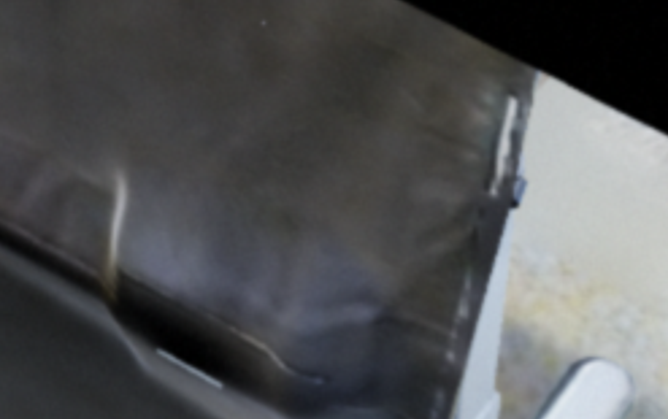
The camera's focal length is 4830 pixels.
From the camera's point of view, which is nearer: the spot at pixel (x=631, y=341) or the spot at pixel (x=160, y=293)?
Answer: the spot at pixel (x=160, y=293)
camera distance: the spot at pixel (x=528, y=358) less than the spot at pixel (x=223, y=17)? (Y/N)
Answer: N
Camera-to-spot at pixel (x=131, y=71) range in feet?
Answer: about 11.6 feet
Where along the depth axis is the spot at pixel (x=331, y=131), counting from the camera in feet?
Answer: about 11.3 feet
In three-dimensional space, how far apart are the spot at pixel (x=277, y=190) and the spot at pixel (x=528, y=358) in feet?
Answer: about 4.1 feet
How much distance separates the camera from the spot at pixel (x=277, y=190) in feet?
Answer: about 11.6 feet
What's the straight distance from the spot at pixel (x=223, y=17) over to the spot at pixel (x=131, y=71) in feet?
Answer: about 0.5 feet
